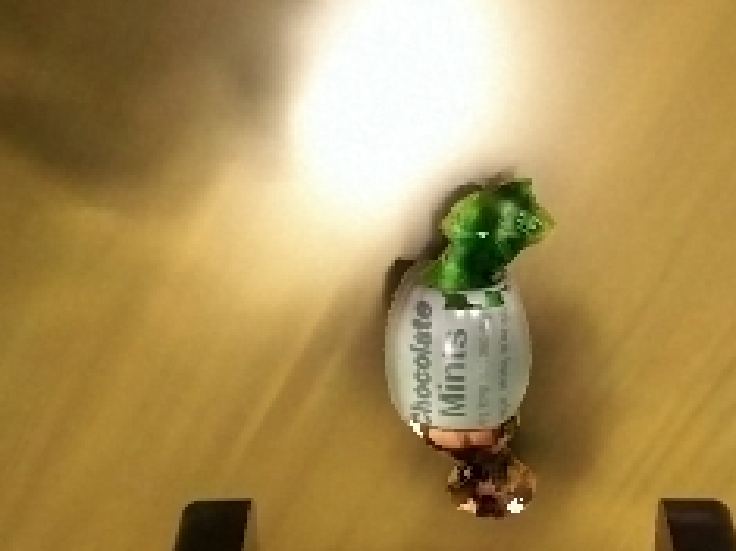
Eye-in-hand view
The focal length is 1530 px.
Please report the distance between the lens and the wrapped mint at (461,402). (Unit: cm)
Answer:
Around 22.0 cm.
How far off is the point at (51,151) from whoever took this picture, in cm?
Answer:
Estimated at 21.9 cm.
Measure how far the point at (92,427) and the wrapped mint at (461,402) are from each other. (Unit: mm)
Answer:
Around 61 mm, point to point.
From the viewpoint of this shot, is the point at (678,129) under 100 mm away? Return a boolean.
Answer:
False
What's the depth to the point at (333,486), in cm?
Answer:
It's roughly 24.6 cm from the lens.
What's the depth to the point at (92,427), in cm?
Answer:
Its depth is about 24.1 cm.
